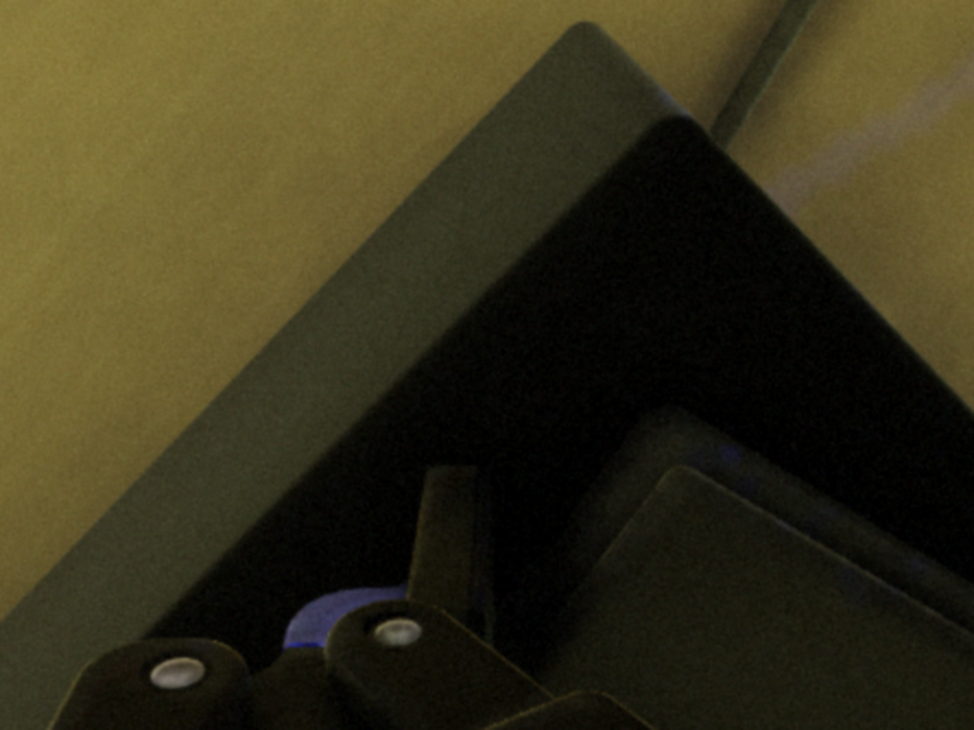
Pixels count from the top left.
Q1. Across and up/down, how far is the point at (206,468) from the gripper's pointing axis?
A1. Left: 8.5cm and down: 1.0cm.

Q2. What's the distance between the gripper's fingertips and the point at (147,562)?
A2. Roughly 9.4cm.

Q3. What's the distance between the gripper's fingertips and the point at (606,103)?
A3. Roughly 5.7cm.

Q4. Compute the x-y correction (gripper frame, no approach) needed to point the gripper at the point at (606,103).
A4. Left: 2.3cm and up: 4.9cm.

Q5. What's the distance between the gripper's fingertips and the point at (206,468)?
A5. Roughly 9.3cm.

